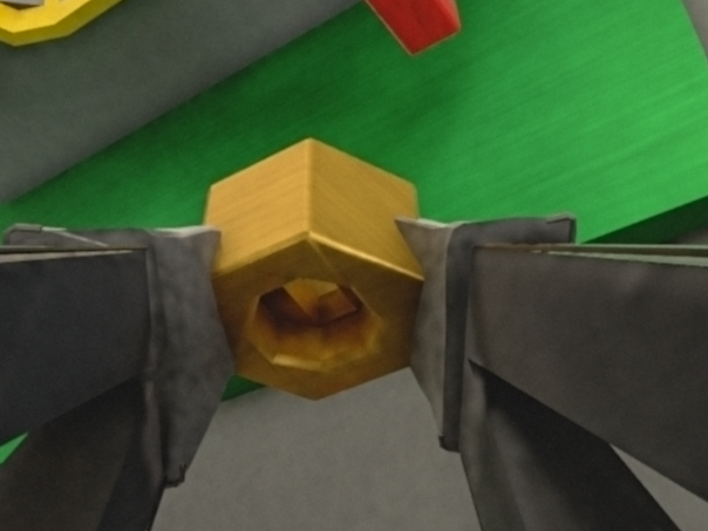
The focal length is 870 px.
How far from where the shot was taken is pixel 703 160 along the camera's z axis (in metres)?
0.13

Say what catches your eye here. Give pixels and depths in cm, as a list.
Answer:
- nut (347,310): 8.8 cm

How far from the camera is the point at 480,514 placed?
72 millimetres

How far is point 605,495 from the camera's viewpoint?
6.2cm

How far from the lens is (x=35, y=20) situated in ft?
0.64

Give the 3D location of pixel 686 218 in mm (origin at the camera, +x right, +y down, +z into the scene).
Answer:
(51, -7, 135)

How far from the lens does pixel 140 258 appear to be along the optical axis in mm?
65

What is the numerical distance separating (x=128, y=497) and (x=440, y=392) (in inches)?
1.09

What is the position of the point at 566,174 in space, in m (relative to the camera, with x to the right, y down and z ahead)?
(0.036, -0.015, 0.147)

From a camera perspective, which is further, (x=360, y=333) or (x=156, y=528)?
(x=156, y=528)

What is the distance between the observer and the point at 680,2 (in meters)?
0.15

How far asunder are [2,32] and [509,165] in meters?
0.12

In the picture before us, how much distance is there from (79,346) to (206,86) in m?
0.17

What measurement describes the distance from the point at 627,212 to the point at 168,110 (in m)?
0.13

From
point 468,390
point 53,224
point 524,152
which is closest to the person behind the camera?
point 468,390

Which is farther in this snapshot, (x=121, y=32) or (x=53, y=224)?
(x=53, y=224)

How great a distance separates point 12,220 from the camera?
247mm

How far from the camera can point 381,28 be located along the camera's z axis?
0.19m
